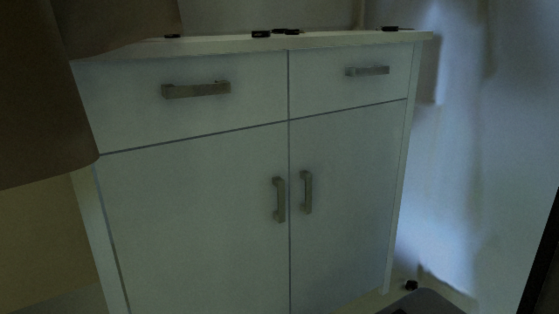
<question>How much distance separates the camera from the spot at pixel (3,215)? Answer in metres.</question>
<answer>0.921 meters</answer>
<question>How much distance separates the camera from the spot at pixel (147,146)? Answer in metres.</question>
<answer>0.527 meters</answer>
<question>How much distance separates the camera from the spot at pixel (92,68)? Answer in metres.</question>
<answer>0.449 meters</answer>
